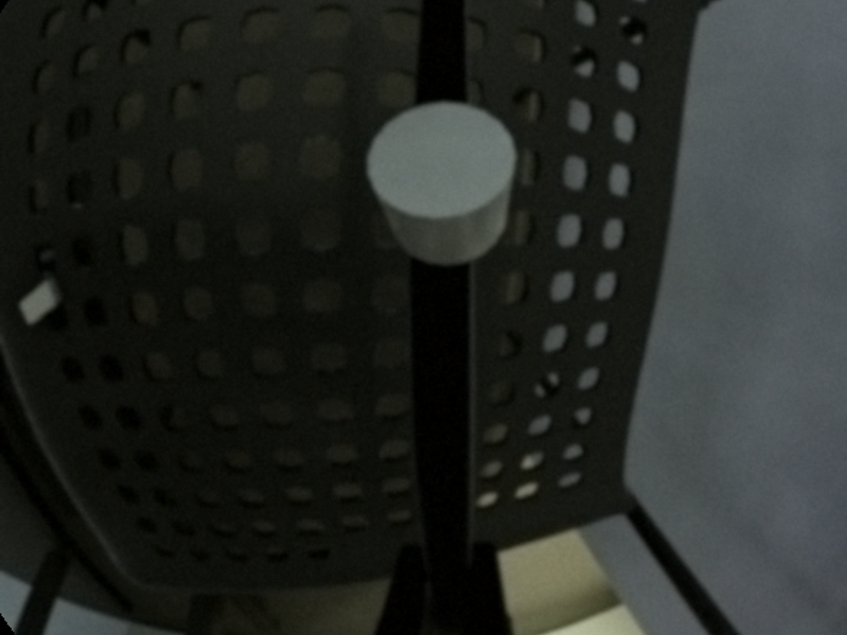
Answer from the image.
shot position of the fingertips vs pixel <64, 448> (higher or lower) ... lower
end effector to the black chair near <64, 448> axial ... 0.032m
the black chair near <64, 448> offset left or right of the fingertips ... 0.178m left
